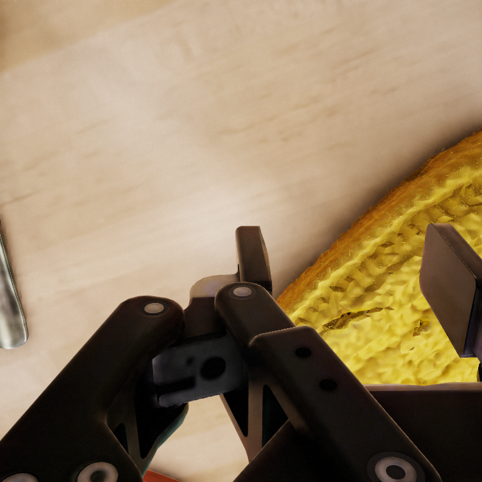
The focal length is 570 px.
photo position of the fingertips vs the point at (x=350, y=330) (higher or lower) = Higher.
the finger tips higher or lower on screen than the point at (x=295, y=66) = Lower.
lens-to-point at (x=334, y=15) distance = 9 in.
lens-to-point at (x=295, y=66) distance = 10 in.
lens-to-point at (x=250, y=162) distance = 10 in.
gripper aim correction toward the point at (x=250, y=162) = 1 in left, then 0 in up.
